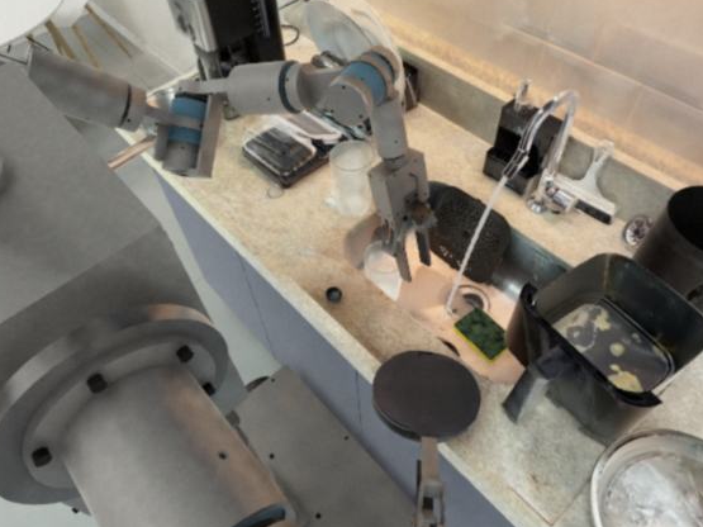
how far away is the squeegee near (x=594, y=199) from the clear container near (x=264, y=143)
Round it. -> It comes to 0.67 metres.
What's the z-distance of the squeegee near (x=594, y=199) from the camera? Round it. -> About 1.02 metres.
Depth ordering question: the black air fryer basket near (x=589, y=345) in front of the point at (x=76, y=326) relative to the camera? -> no
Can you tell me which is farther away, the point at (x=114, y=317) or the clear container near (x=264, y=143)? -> The clear container near (x=264, y=143) is more distant.
